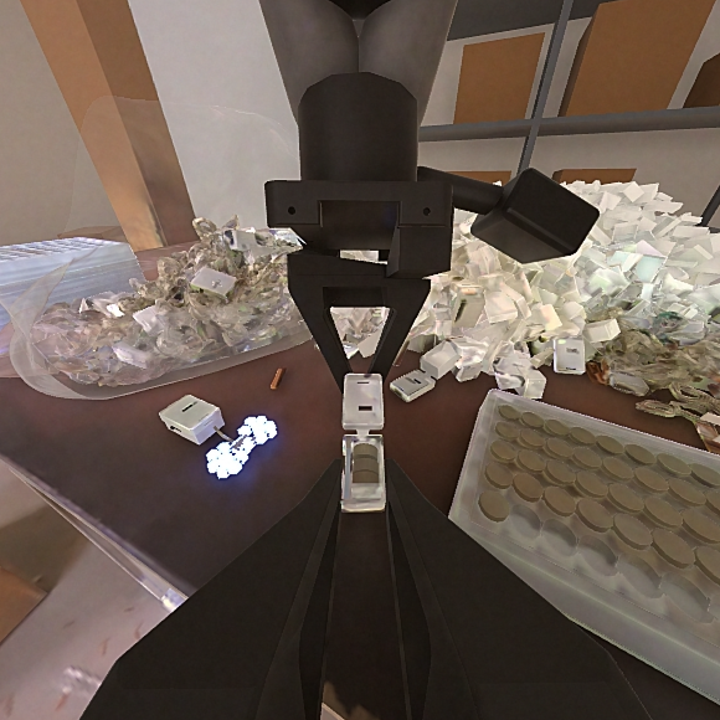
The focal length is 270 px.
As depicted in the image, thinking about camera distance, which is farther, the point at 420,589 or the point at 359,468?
the point at 359,468

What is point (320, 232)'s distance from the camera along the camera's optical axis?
133 mm

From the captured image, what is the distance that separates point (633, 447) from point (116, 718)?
187 millimetres

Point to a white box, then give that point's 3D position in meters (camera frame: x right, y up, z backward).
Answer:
(353,495), at (-0.003, -0.054, -0.109)

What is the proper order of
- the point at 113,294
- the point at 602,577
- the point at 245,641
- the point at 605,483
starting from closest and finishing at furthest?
1. the point at 245,641
2. the point at 602,577
3. the point at 605,483
4. the point at 113,294

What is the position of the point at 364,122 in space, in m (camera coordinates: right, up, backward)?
(0.002, 0.092, -0.101)

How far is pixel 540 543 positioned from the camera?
0.10m

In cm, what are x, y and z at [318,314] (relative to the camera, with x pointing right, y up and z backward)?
(-2.0, 2.3, -12.9)

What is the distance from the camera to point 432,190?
3.40 inches

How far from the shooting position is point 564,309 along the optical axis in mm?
206

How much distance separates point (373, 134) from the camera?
0.334 ft

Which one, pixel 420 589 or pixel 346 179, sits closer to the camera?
pixel 420 589

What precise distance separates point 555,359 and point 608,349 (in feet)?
0.13

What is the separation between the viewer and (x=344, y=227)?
12.3 cm

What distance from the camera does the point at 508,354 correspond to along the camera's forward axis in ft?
0.65

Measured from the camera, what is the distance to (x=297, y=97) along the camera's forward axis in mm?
112

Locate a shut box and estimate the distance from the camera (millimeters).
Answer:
(205, 278), 200 millimeters

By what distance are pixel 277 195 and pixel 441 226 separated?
5.6cm

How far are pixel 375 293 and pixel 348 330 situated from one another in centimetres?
9.0
